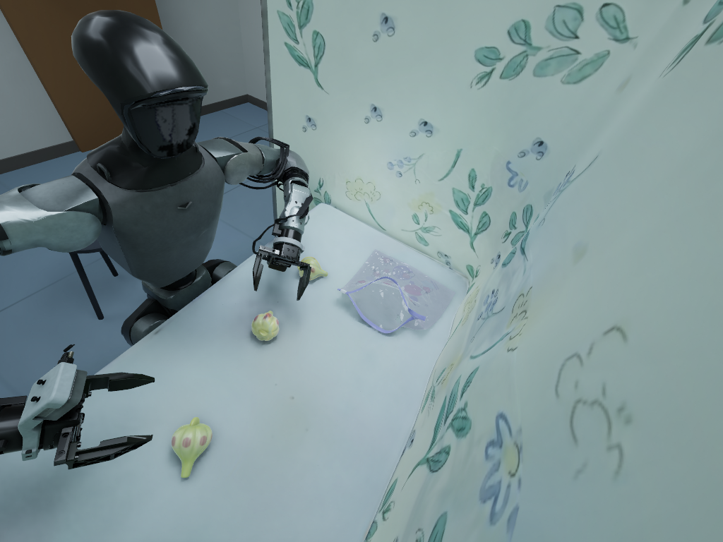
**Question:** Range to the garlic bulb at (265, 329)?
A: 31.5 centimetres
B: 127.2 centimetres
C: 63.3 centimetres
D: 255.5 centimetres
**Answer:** C

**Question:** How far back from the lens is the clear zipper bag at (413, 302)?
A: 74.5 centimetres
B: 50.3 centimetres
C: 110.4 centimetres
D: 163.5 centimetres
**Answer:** A

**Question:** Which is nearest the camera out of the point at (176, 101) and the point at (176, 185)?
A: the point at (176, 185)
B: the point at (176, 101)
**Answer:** B

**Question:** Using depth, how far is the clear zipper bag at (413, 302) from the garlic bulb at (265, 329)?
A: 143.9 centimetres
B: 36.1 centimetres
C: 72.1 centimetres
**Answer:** B

